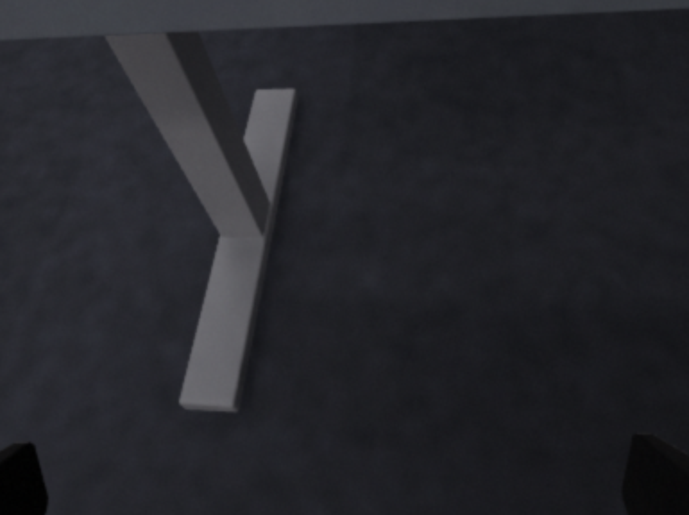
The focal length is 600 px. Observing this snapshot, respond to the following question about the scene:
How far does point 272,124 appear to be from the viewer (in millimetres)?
1085

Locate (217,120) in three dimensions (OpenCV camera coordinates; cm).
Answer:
(-16.2, -17.6, 75.9)

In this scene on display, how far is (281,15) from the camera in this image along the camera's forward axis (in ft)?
0.441

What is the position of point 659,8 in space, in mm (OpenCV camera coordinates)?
(68, -54, 124)

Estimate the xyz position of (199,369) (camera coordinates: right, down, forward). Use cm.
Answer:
(-20.3, 15.4, 87.1)

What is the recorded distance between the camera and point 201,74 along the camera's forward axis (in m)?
0.704

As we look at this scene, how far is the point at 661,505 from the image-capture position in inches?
3.71

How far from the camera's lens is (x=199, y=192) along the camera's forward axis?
2.843ft

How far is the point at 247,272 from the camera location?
93.8 cm

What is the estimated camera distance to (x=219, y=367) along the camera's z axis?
2.848 feet

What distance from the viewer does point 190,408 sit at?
0.866 metres

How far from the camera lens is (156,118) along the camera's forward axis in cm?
73.3
